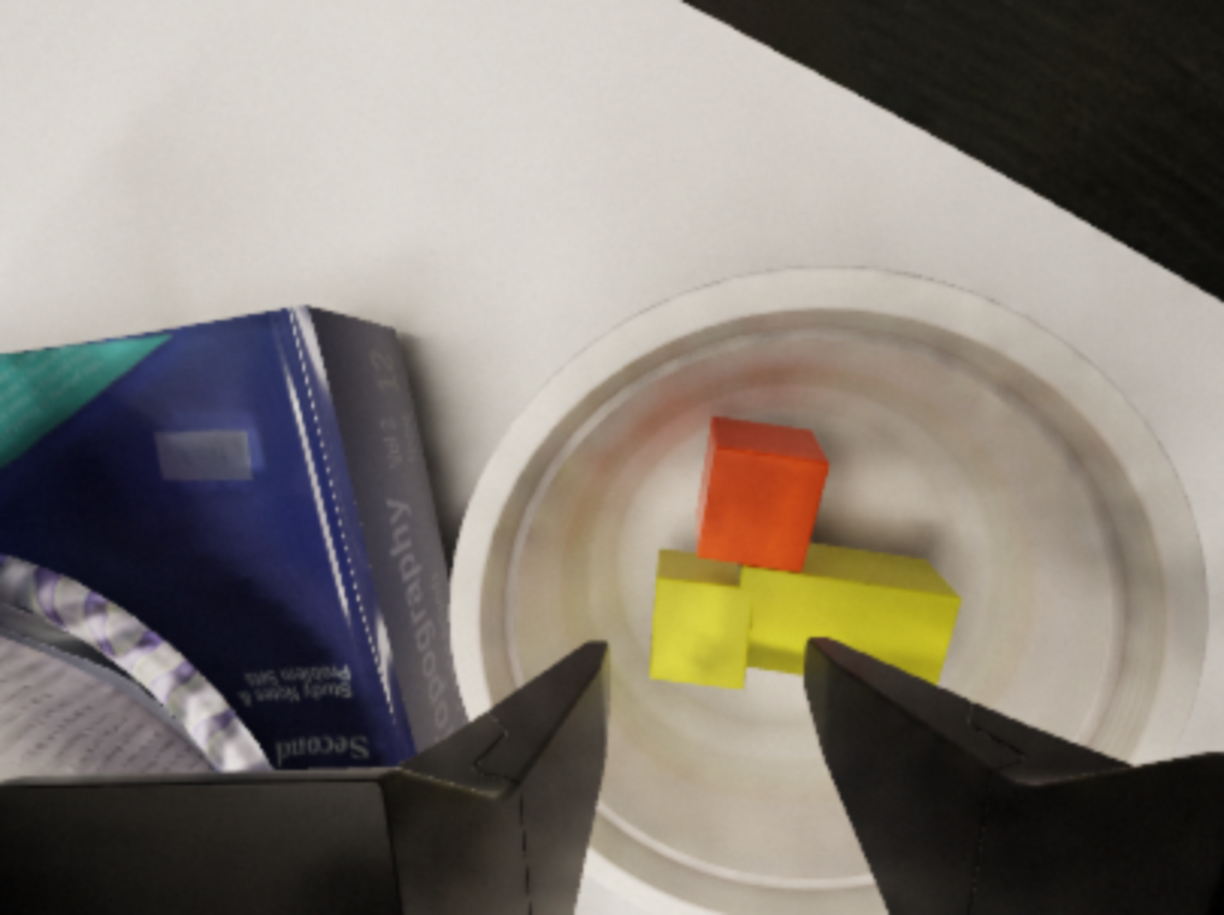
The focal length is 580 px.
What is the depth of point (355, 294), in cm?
17.7
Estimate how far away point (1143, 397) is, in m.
0.16
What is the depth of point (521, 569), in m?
0.14
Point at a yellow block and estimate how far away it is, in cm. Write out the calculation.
Location: (687, 626)
Endpoints: (653, 615), (752, 623)
Size in the image = √((752 - 653)² + (623 - 615)²) = 99 px
Actual size ≈ 2.6 cm
Distance = focal length × actual size / size in the image = 580 × 2.6 / 99 = 15.2 cm
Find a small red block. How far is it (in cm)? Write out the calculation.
Location: (757, 523)
Endpoints: (751, 564), (771, 425)
Size in the image = √((771 - 751)² + (564 - 425)²) = 140 px
Actual size ≈ 3.7 cm
Distance = focal length × actual size / size in the image = 580 × 3.7 / 140 = 15.3 cm
